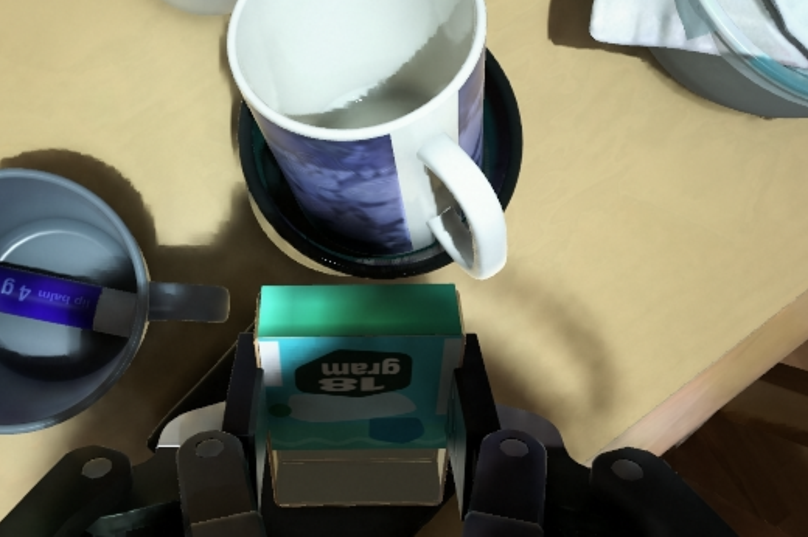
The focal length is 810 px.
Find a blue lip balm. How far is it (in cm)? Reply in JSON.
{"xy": [45, 297], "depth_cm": 33.3}
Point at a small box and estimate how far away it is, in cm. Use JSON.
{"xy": [381, 430], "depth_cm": 18.9}
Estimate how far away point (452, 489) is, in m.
0.343
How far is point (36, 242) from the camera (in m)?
0.352
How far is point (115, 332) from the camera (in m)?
0.341
